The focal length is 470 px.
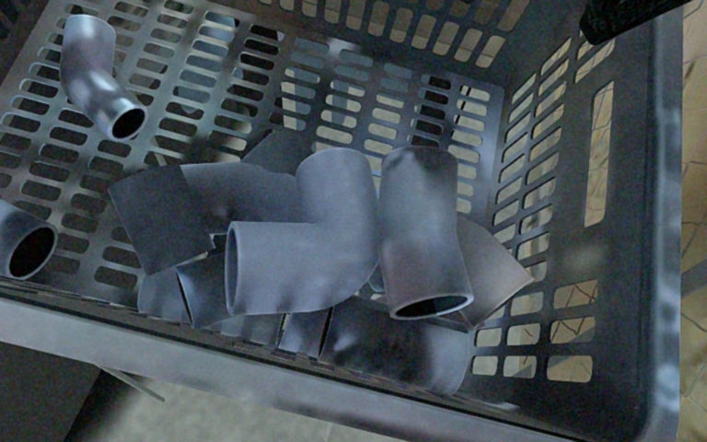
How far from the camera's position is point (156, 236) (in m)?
0.26

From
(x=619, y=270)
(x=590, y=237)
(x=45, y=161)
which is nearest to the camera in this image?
(x=619, y=270)

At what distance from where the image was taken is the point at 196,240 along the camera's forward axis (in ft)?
0.87

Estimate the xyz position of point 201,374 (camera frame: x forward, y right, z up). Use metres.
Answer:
(0.158, -0.052, -0.052)

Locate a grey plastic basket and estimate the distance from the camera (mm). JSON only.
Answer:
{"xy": [90, 317], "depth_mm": 163}

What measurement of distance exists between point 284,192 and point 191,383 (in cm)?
15.8

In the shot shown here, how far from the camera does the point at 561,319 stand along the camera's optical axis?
0.787 feet

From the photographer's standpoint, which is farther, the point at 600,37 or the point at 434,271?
the point at 434,271

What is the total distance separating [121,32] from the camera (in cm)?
38.1

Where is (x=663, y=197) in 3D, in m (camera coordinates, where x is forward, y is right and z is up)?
(0.203, 0.135, 0.010)

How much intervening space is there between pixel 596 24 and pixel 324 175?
14.7 centimetres

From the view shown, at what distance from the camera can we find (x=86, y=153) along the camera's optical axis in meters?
0.35

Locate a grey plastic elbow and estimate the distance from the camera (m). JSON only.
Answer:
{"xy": [283, 275], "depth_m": 0.220}

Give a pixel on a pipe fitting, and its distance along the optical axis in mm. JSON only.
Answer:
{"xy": [413, 211], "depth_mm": 239}

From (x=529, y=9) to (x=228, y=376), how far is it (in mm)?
322

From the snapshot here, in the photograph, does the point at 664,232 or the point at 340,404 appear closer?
the point at 340,404

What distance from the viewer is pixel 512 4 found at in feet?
1.13

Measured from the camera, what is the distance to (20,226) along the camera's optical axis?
0.29 metres

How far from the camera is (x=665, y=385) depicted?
0.18 m

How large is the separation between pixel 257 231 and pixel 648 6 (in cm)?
18.3
